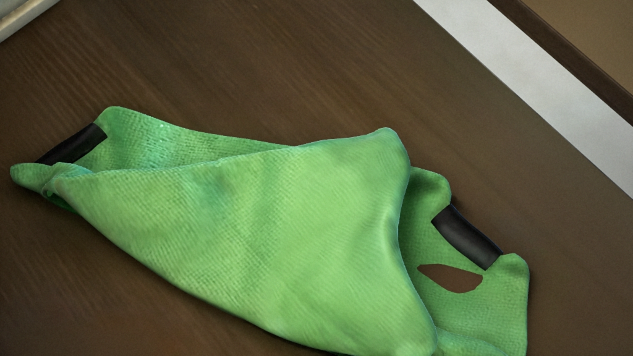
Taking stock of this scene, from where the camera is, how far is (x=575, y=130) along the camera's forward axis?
68.85 inches

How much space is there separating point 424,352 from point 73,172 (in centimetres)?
20.9

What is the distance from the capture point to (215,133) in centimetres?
79.5

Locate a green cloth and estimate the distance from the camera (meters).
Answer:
(321, 254), 0.703 meters

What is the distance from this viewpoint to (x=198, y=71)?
82.7 centimetres

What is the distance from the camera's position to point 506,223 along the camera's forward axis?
0.749 m

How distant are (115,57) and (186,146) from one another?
3.35 inches

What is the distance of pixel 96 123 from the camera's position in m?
0.795

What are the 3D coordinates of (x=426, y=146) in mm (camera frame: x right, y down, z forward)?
(60, -17, 786)

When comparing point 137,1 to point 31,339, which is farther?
point 137,1

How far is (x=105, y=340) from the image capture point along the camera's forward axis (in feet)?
2.310

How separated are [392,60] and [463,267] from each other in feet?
0.507

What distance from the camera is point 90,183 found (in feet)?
2.405

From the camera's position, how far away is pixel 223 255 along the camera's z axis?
28.61 inches

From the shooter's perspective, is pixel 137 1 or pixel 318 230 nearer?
pixel 318 230

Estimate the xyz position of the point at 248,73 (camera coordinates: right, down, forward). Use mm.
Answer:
(-39, -59, 825)

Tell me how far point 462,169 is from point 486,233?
4.5 centimetres

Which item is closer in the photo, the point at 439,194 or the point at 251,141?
the point at 439,194
